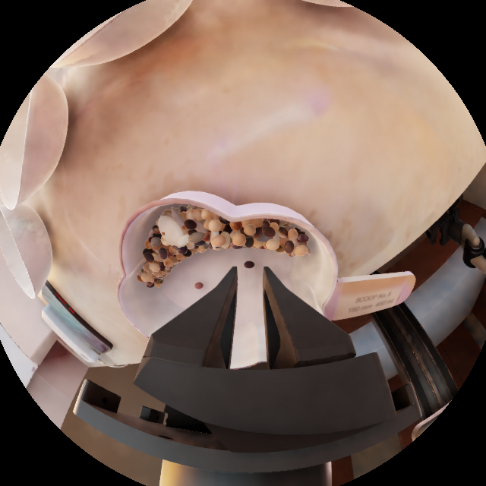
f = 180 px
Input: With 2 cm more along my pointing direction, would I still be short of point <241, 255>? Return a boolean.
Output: false
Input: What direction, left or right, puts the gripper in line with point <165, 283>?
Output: left
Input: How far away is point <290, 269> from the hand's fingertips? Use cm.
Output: 3.0 cm
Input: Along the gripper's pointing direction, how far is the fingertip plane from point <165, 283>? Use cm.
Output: 0.7 cm
